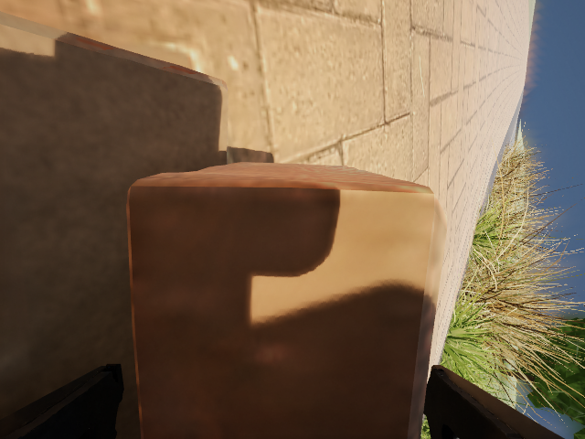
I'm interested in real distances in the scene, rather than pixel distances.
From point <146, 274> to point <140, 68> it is 7 centimeters.
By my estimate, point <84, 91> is 9 centimeters from the camera.
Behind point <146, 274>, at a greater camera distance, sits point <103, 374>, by 3 centimeters.
